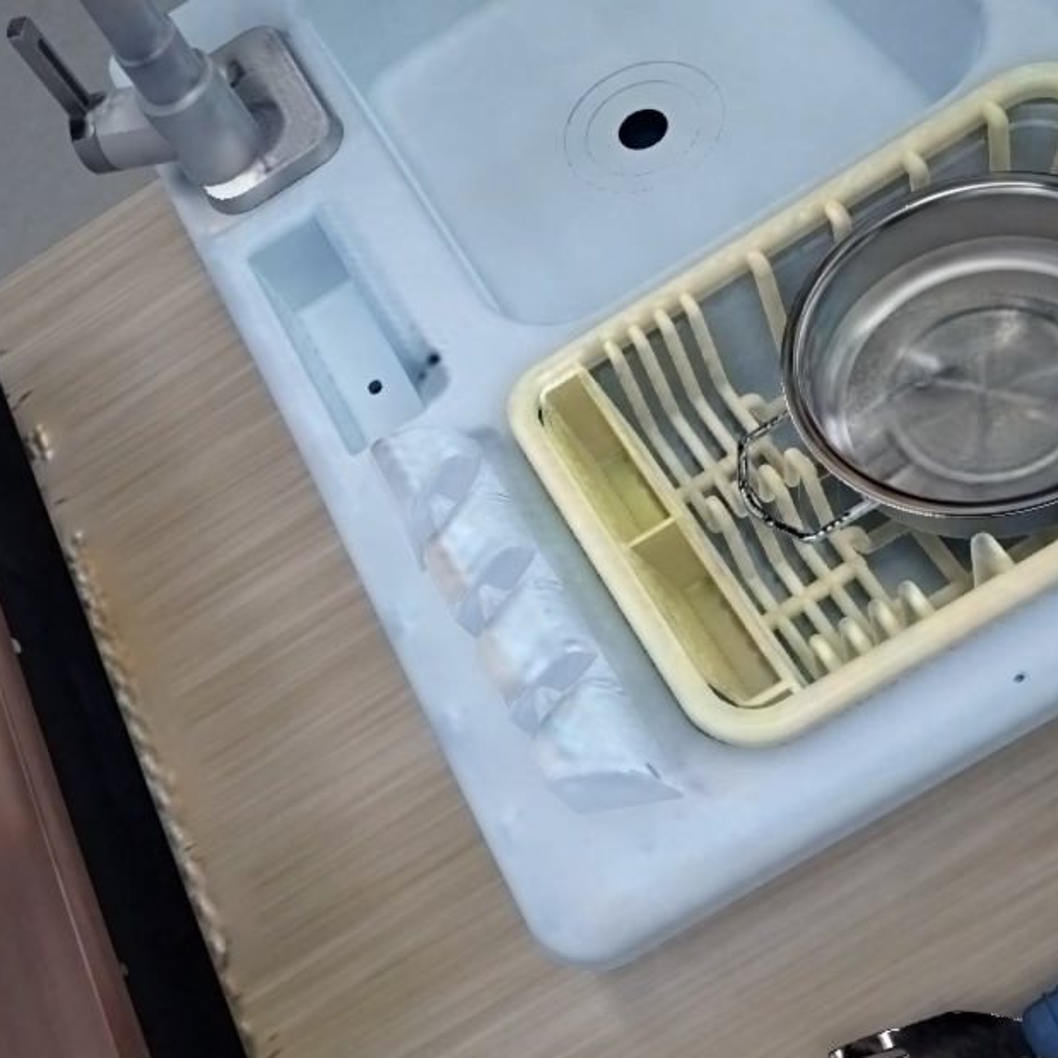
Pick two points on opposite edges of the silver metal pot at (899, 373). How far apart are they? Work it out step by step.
True span ≈ 9.9 cm
Opposite edges: (978, 174), (1006, 538)
Span in pixels = sqrt((1006 - 978)^2 + (538 - 174)^2) = 365 px
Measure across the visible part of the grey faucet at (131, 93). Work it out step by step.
True span ≈ 5.3 cm
Opposite edges: (70, 130), (202, 51)
Span in pixels = sqrt((202 - 70)^2 + (130 - 51)^2) = 154 px
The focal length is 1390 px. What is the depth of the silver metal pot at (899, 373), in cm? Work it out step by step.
Distance = focal length * true span / span in pixels = 1390 * 9.9 / 365 = 37.7 cm
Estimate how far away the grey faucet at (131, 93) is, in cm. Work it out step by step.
Distance = focal length * true span / span in pixels = 1390 * 5.3 / 154 = 47.8 cm
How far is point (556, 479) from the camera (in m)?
0.38
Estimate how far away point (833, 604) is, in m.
0.40
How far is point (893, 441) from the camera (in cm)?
38.6
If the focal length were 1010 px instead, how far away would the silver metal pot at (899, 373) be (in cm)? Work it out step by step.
Distance = focal length * true span / span in pixels = 1010 * 9.9 / 365 = 27.4 cm
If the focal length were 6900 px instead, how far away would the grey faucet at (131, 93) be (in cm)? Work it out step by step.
Distance = focal length * true span / span in pixels = 6900 * 5.3 / 154 = 237.5 cm
